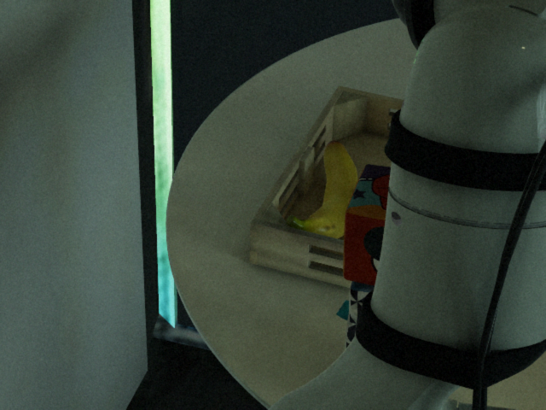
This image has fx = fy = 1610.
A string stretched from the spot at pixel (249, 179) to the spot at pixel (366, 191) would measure 0.43 m.
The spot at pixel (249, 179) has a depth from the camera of 1.80 m.
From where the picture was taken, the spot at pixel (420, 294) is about 0.92 m away.
